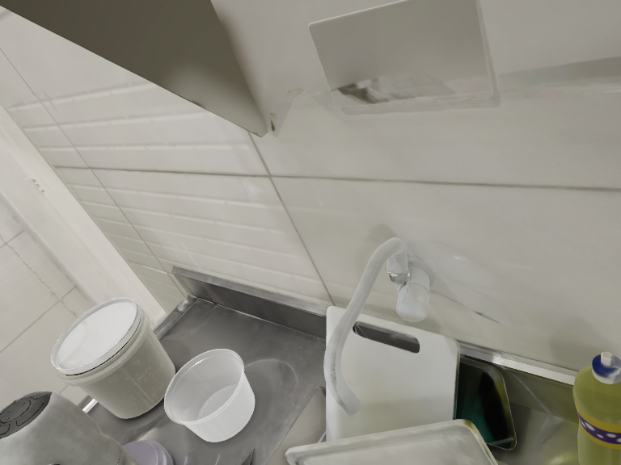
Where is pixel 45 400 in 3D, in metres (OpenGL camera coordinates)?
(-0.291, -0.185, -0.518)

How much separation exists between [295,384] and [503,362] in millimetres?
393

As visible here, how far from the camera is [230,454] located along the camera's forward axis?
0.829 m

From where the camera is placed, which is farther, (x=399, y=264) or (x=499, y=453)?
(x=499, y=453)

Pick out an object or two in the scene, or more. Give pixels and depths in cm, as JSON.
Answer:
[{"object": "white round lid", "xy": [77, 356], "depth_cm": 91.7}, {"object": "white wall tap knob", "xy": [414, 308], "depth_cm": 59.5}, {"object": "empty translucent tub", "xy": [206, 388], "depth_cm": 94.7}, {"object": "white wall tap spout", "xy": [333, 352], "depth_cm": 47.0}]

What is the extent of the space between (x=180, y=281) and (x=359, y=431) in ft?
2.072

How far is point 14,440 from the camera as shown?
482mm

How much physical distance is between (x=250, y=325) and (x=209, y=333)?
4.20 inches

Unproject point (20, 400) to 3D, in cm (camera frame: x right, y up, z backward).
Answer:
(-32.5, -18.9, -52.9)

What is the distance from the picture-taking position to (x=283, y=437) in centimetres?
81.8

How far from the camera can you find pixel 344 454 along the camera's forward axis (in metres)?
0.761

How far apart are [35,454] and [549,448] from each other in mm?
639

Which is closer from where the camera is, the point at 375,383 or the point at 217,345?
the point at 375,383

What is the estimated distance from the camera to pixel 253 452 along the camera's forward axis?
0.812 meters

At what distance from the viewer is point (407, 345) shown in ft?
2.581

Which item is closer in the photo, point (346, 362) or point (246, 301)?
point (346, 362)

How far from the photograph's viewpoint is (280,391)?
0.900 m

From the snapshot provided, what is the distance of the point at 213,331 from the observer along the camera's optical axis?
1.118 m
